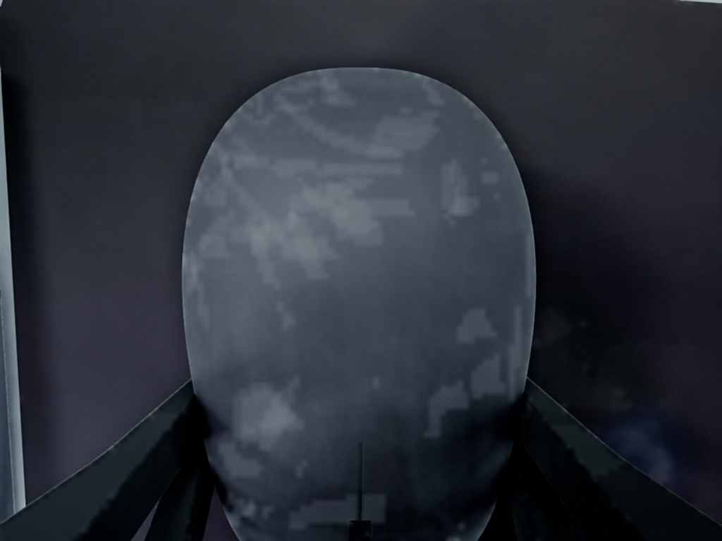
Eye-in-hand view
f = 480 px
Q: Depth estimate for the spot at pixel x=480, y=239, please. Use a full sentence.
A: The depth of the spot at pixel x=480, y=239 is 7.9 centimetres.
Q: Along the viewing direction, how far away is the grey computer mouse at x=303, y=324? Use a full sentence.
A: The grey computer mouse at x=303, y=324 is at a depth of 7.7 centimetres.
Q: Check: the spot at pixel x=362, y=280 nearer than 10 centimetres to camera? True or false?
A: true
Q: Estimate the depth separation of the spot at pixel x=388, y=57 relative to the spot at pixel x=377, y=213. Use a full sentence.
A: The spot at pixel x=388, y=57 is more remote from the camera than the spot at pixel x=377, y=213 by 4.0 centimetres.
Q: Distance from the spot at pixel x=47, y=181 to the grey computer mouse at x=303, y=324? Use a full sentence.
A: A string stretched from the grey computer mouse at x=303, y=324 to the spot at pixel x=47, y=181 would measure 8.8 centimetres.
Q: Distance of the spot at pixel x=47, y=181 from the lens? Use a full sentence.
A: The camera sees the spot at pixel x=47, y=181 at a depth of 12.1 centimetres.
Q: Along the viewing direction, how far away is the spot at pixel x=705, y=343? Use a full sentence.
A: The spot at pixel x=705, y=343 has a depth from the camera of 12.8 centimetres.
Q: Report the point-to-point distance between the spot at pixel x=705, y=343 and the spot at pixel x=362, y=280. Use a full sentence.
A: Between the spot at pixel x=705, y=343 and the spot at pixel x=362, y=280, the distance is 10.6 centimetres.
